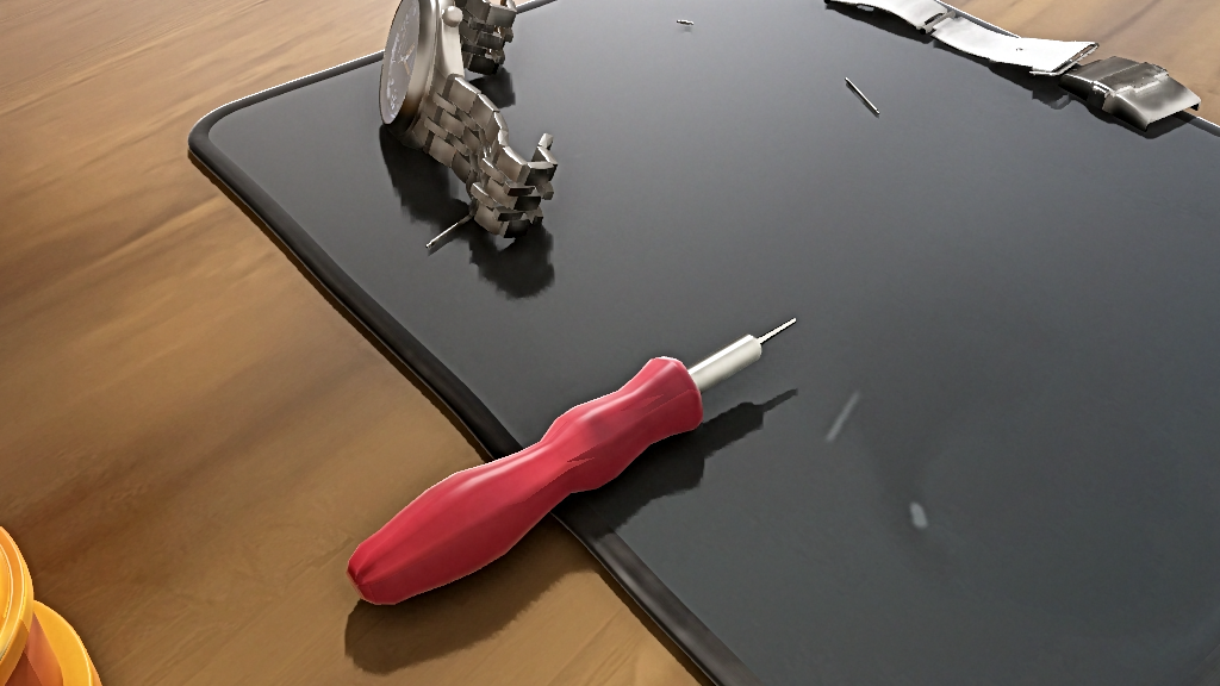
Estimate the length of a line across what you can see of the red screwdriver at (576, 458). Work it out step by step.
Real size ≈ 1.5 cm
Endpoints: (554, 420), (595, 489)
Apparent size = √((595 - 554)² + (489 - 420)²) = 80 px
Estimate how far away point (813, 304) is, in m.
0.27
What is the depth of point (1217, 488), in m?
0.23
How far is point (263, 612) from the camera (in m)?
0.21
